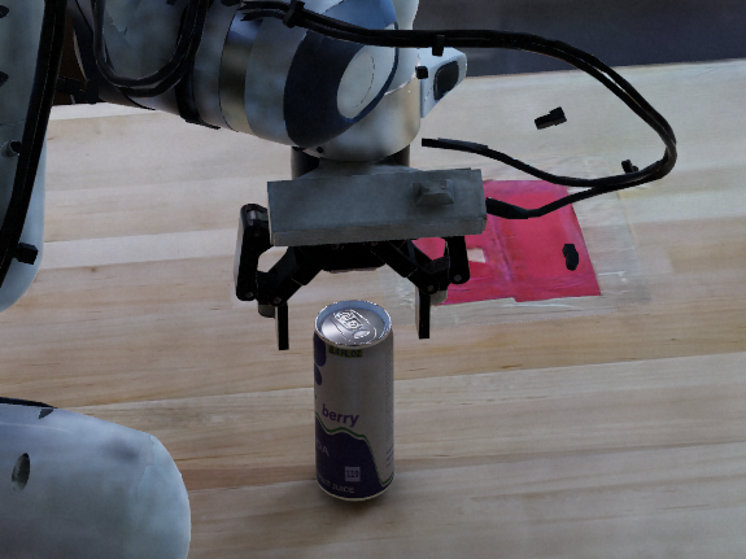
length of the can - 0.14 m
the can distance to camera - 2.05 m
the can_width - 0.05 m
